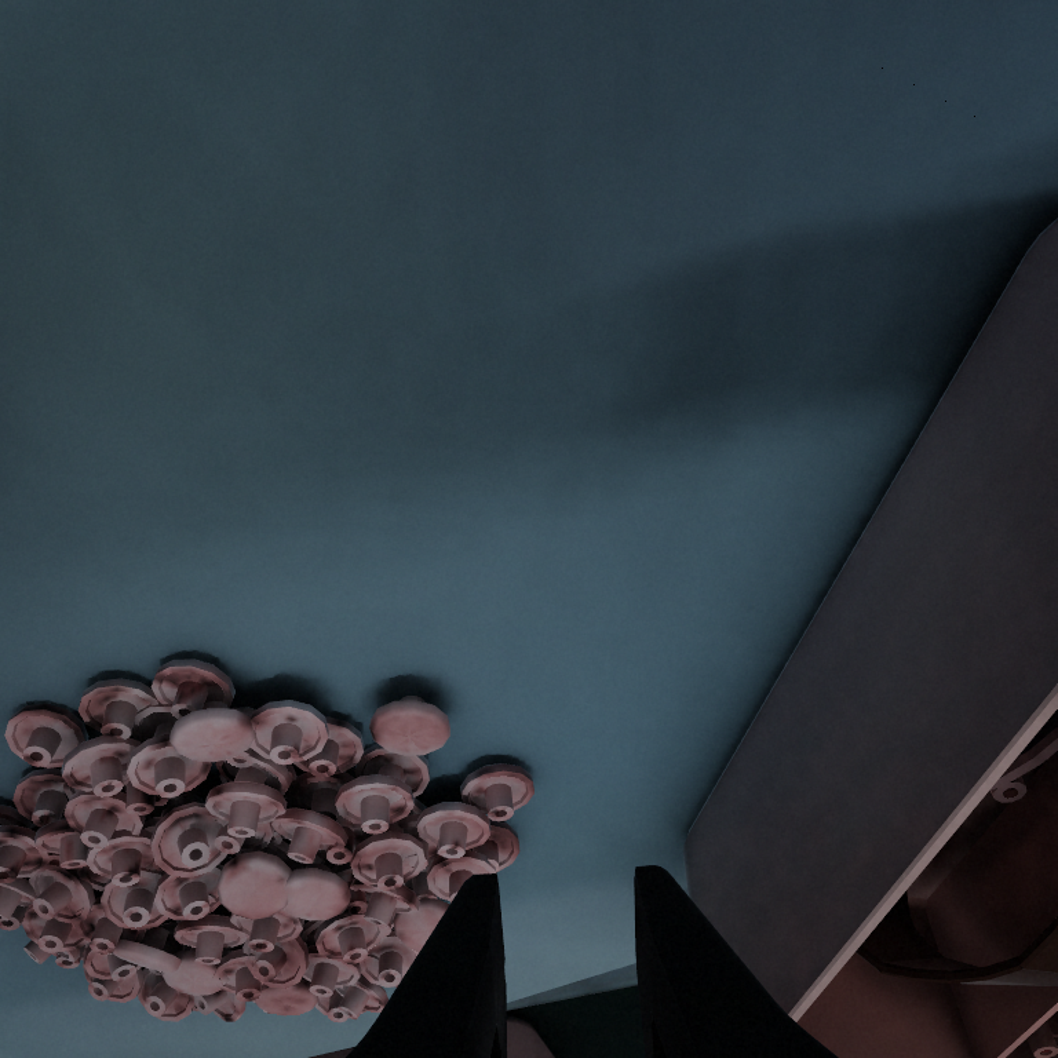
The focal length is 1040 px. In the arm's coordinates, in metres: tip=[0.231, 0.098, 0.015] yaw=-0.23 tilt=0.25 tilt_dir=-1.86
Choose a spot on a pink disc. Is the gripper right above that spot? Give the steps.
Pink disc: pixel (113, 697)
Where the gripper would land: (549, 476)
Error right in the image ≈ -0.089 m
Error up in the image ≈ -0.045 m
Image right, in the arm's axes = (cos(yaw), sin(yaw)) = (cos(-0.23), sin(-0.23)) = (0.974, -0.228)
Image up, in the arm's axes = (-sin(yaw), cos(yaw)) = (0.228, 0.974)
Move = error right * image right + error up * image up = -0.089 * (0.974, -0.228) + (-0.045) * (0.228, 0.974) = (-0.097, -0.024) m
New position = tip + move = (0.231, 0.098) + (-0.097, -0.024) = (0.134, 0.074) m
Length of the move = sqrt((-0.097)^2 + (-0.024)^2) = 0.100 m
Lined up (within 0.02 m)? 0.100 >= 0.02, so no
